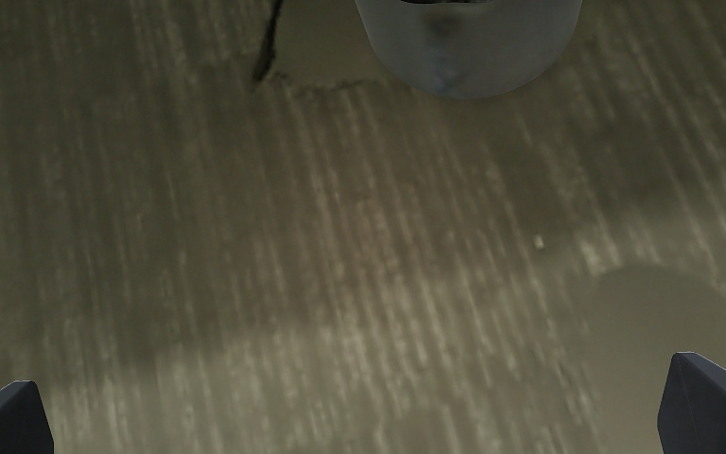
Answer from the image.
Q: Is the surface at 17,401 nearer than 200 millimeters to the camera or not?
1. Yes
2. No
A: 1
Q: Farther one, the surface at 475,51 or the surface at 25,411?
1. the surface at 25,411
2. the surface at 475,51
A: 2
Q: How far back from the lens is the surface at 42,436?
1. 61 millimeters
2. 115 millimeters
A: 2
